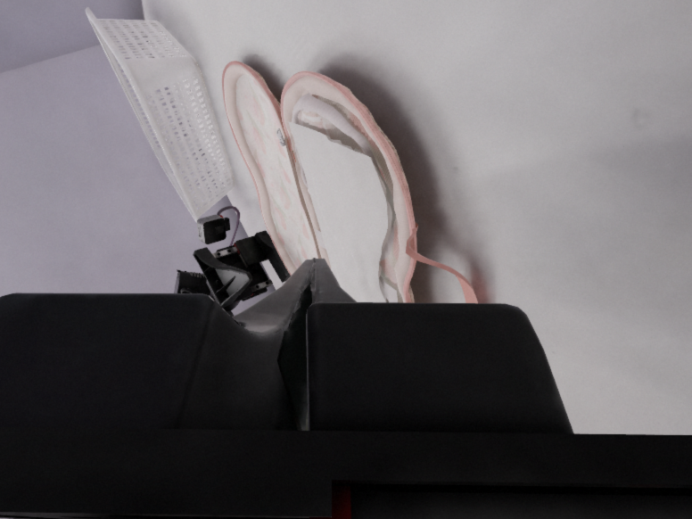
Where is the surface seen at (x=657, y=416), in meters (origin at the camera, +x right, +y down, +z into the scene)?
(0.147, 0.074, 0.191)

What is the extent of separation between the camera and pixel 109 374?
29 mm

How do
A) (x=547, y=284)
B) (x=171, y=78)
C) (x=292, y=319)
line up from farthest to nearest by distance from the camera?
1. (x=171, y=78)
2. (x=547, y=284)
3. (x=292, y=319)

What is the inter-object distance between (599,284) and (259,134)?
39.3cm

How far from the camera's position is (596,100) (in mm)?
141

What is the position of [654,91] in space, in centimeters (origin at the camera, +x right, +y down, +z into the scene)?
(9.9, -5.5, 12.6)

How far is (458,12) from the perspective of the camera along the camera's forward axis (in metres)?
0.17

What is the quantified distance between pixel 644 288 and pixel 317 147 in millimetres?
210

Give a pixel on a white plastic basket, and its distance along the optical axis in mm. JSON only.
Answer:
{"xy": [148, 80], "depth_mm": 517}

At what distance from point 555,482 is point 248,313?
0.224 feet

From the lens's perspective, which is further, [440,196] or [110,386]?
[440,196]

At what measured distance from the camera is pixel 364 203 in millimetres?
261

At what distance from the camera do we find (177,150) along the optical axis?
0.61 metres

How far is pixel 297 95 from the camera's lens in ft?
0.94

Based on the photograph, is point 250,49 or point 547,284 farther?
point 250,49

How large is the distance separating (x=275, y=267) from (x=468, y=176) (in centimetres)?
47.7

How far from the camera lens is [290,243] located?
56.4cm

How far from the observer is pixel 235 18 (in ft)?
1.20
